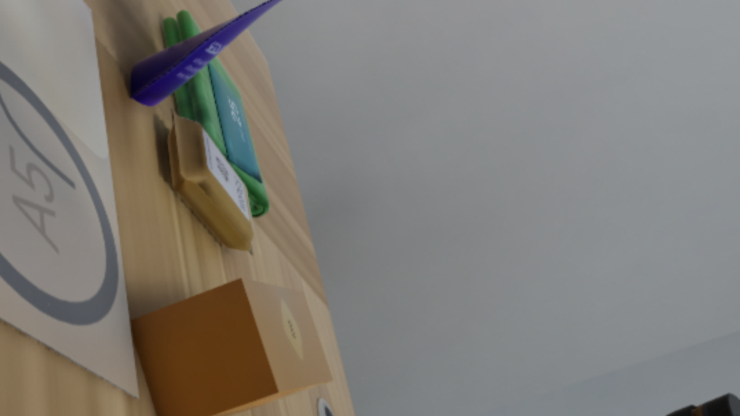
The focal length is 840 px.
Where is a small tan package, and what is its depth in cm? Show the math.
Location: (217, 201)
Endpoints: (169, 131), (250, 242)
Apparent span = sqrt((250 - 169)^2 + (242 - 131)^2) = 137 px
Actual span ≈ 12.0 cm
Depth = focal length * actual span / apparent span = 840 * 12.0 / 137 = 73.6 cm
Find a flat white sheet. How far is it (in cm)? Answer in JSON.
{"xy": [15, 98], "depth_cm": 48.0}
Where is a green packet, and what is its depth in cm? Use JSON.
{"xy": [229, 110], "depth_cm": 82.7}
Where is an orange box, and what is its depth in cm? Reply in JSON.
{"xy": [208, 350], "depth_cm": 50.5}
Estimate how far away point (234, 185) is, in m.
0.747
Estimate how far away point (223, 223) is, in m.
0.727
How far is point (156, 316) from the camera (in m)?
0.515
